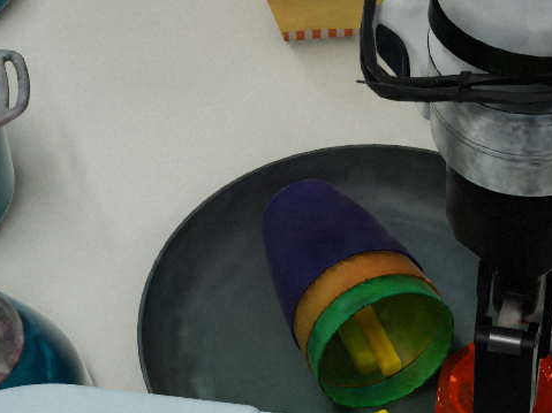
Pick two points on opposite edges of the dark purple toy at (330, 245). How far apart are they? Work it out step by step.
Real span ≈ 6.4 cm
Opposite edges: (272, 281), (375, 218)
Span in the image = √((375 - 272)² + (281 - 218)²) = 121 px
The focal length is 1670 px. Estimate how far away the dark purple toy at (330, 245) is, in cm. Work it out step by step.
Distance from the camera = focal length · real span / span in the image = 1670 · 6.4 / 121 = 88.3 cm
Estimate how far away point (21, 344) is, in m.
0.81
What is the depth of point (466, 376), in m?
0.88
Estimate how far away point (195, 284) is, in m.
0.91
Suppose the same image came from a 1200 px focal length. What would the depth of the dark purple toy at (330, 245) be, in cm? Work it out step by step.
Distance from the camera = focal length · real span / span in the image = 1200 · 6.4 / 121 = 63.5 cm
